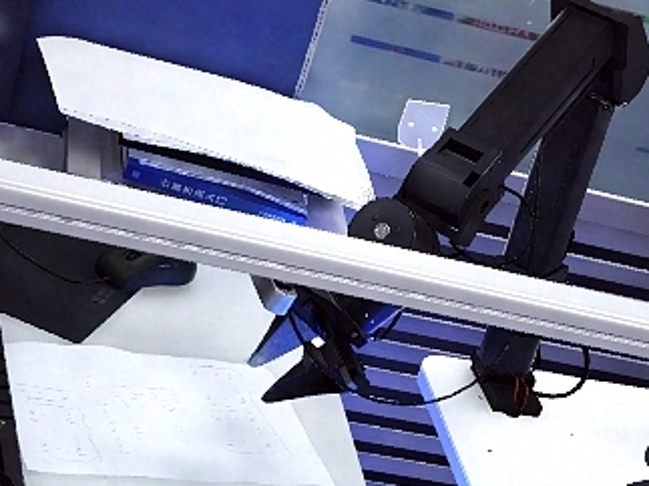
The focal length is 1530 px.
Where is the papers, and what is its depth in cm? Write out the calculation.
Location: (276, 141)
Edges: (46, 68), (365, 166)
Size in pixels = √((365 − 46)² + (166 − 68)²) = 334 px
Real size ≈ 40.0 cm
Depth = focal length × real size ÷ size in pixels = 1530 × 40.0 ÷ 334 = 183.2 cm
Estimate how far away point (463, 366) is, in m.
1.723
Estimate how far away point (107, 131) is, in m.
1.883
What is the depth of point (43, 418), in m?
1.389
